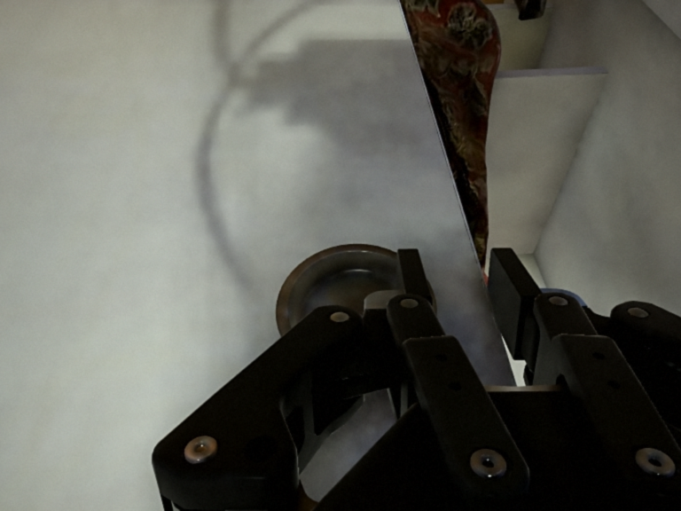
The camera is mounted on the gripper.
Where along the depth axis is the surface at x=124, y=220, counting from the camera? Report lengths in cm. Leave out the unit.
=> 19.5
So how far is the surface at x=461, y=82 from the surface at x=452, y=424? Report lengths in cm. Leave out the unit.
=> 60.4
Which one is deeper in the image, the surface at x=670, y=479 or the surface at x=615, y=80?
=> surface at x=615, y=80
which is deeper the surface at x=440, y=127 or the surface at x=452, y=424
=> surface at x=440, y=127
Distance, the surface at x=124, y=220 to the surface at x=670, y=479? Report lengths in cm. Leave out the unit.
=> 18.8
How far away from the viewer does the surface at x=461, y=82 sit? Report lengths in cm. Leave out the unit.
=> 61.4
Give me the range from the camera to the surface at x=244, y=51. Report lengths in cm. Leave out the unit.
=> 27.4
How far is the surface at x=244, y=51 to the surface at x=440, y=127? Report lengths in cm. Leave out the unit.
=> 42.6
